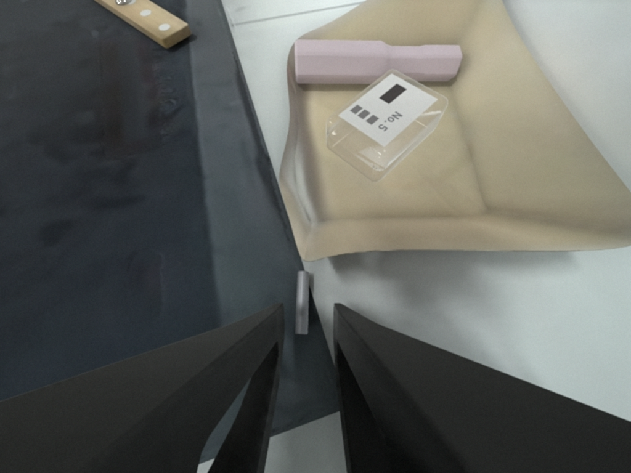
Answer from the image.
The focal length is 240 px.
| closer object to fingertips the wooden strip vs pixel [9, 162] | pixel [9, 162] |
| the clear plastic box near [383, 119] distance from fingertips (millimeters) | 101 |
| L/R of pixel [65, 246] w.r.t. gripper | left |
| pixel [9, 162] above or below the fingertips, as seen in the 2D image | above |
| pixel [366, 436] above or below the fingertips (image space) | below |
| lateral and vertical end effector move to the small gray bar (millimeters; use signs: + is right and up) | -2, -6 |
